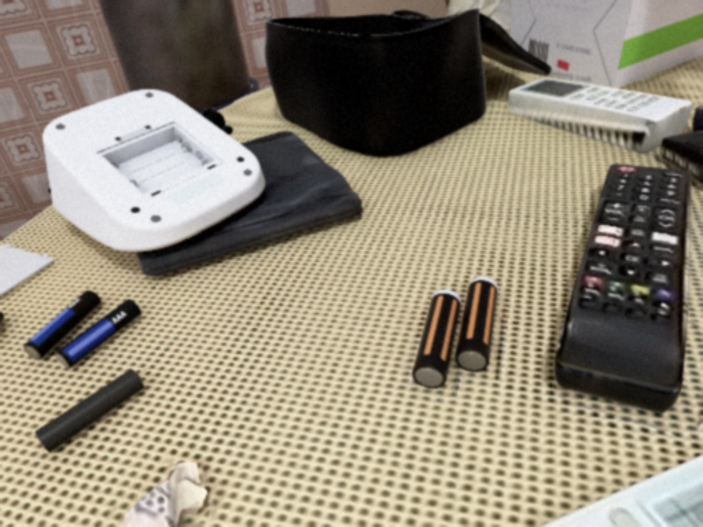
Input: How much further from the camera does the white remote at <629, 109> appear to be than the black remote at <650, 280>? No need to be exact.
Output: 15 cm
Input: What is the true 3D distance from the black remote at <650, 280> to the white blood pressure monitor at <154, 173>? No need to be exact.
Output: 28 cm
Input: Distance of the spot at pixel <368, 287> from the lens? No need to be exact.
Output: 28 cm
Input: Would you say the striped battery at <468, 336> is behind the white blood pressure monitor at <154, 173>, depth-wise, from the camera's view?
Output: no
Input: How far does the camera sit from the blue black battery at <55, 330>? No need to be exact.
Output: 27 cm
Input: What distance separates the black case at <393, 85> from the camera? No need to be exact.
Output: 37 cm
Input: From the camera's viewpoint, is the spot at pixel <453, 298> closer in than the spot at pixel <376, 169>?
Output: yes
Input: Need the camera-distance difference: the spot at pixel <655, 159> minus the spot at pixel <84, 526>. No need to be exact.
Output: 17 cm
